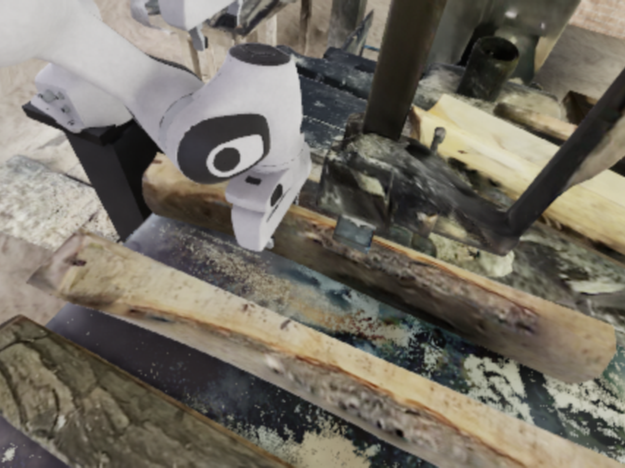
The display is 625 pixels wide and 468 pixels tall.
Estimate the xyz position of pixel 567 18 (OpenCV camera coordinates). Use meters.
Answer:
(0.764, -0.648, 1.093)

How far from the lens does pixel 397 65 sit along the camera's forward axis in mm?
412

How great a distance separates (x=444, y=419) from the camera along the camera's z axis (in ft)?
1.415

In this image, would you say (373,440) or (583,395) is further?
(583,395)

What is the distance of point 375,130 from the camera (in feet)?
1.589

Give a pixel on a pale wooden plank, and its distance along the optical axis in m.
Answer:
[524,331], 0.548 m

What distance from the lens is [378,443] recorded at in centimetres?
51.2

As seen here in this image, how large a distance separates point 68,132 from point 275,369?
2.357ft

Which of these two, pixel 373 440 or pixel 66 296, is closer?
pixel 66 296

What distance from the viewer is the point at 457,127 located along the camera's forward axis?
753 mm

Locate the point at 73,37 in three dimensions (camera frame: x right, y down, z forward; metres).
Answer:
(-0.225, -0.186, 0.354)

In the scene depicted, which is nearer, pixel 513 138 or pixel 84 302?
pixel 84 302

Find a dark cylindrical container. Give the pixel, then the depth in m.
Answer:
(476, 78), 0.975 m

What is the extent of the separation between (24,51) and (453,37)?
1.343 metres

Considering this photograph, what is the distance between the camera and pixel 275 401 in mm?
533

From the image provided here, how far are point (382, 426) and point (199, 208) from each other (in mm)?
435

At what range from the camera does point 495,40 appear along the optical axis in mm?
975

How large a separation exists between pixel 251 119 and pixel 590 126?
34.9cm

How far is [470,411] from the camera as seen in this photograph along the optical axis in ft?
1.434
